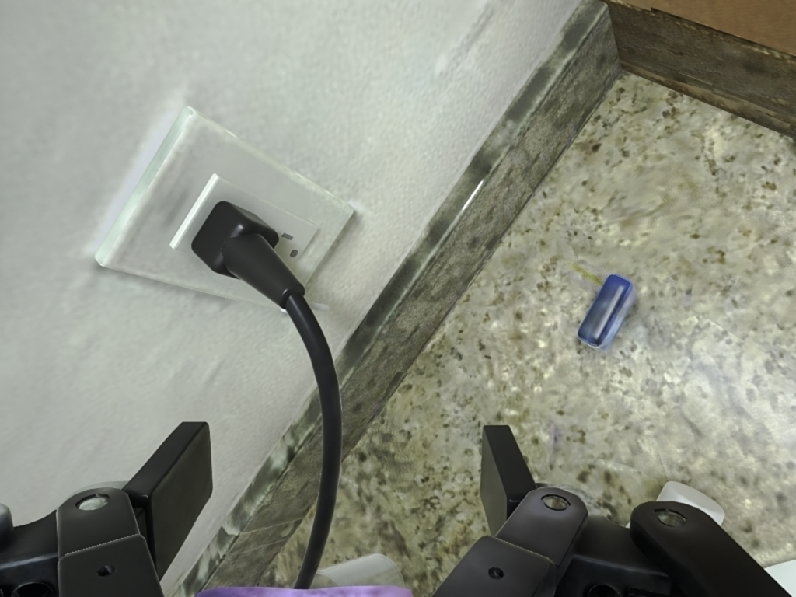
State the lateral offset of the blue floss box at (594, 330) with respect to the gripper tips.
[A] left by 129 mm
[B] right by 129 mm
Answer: [B] right by 129 mm
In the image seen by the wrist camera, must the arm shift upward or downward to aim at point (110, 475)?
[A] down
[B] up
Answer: [A] down
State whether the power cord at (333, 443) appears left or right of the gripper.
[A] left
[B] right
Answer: [A] left
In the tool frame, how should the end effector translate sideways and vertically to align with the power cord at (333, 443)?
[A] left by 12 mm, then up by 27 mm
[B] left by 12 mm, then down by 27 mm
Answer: [B] left by 12 mm, then down by 27 mm
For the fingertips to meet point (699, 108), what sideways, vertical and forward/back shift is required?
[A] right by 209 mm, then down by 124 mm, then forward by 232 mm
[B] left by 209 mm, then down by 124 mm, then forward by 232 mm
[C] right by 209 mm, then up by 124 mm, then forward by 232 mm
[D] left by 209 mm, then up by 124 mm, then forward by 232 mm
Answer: [C] right by 209 mm, then up by 124 mm, then forward by 232 mm
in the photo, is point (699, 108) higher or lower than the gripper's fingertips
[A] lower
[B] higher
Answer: [B] higher
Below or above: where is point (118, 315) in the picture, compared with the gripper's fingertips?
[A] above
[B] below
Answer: [A] above
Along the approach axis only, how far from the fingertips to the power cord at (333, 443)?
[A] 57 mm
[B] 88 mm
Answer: [A] 57 mm
